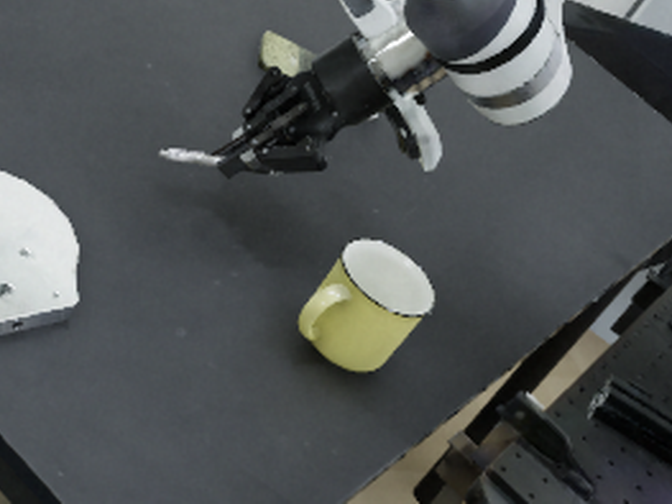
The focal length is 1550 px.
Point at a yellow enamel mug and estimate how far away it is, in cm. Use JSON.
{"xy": [366, 287], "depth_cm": 144.2}
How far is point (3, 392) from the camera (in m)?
1.190
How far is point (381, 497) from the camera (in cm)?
243.3
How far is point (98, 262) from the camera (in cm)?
135.8
